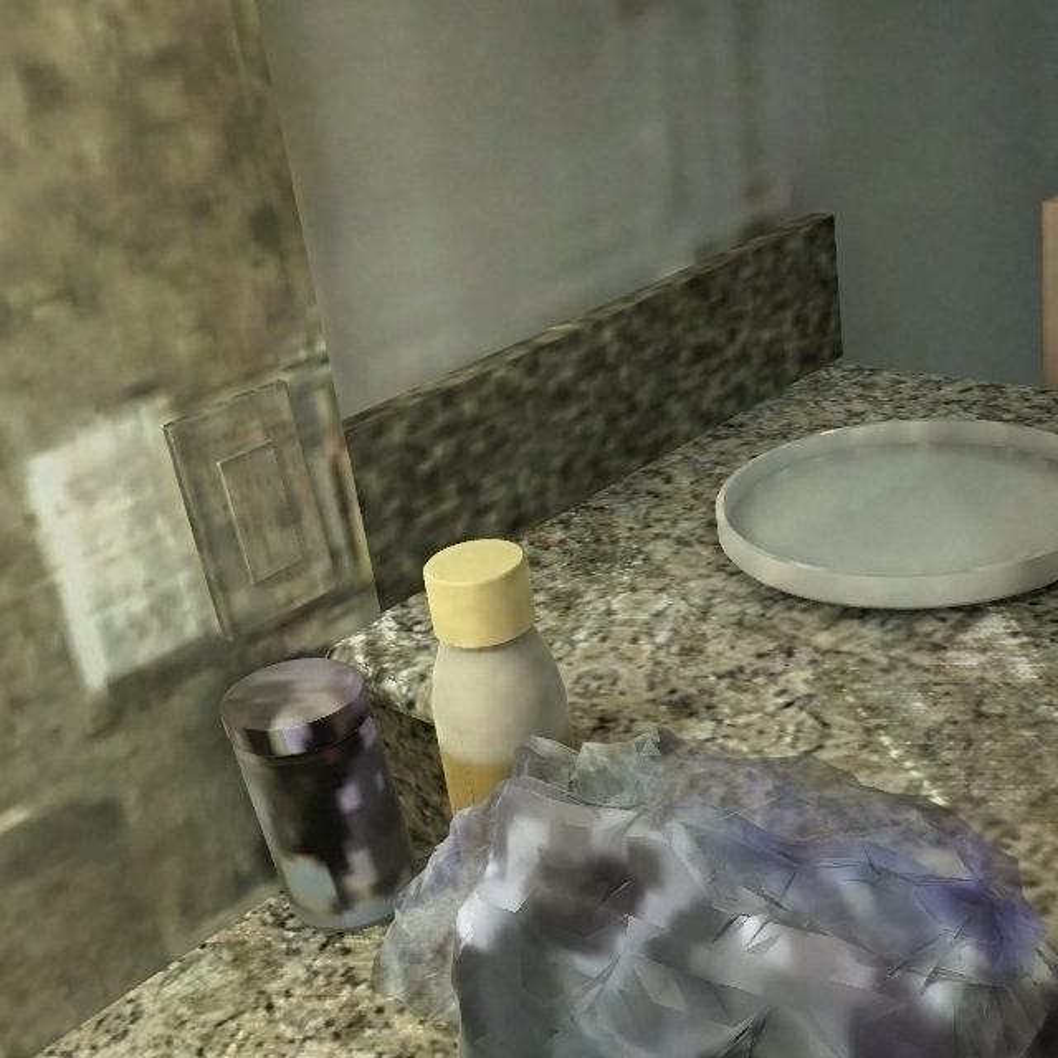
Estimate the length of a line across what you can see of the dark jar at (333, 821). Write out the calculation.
True size: about 13.9 cm
Opposite edges: (281, 663), (369, 927)
Apparent size = sqrt((369 - 281)^2 + (927 - 663)^2) = 278 px
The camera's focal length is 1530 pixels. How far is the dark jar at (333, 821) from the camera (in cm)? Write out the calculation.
Distance = focal length * true size / apparent size = 1530 * 13.9 / 278 = 76.5 cm
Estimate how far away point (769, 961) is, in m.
0.503
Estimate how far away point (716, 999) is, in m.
0.517
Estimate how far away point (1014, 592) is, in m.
0.732
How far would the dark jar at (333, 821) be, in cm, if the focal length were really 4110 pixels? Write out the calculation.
Distance = focal length * true size / apparent size = 4110 * 13.9 / 278 = 205.5 cm
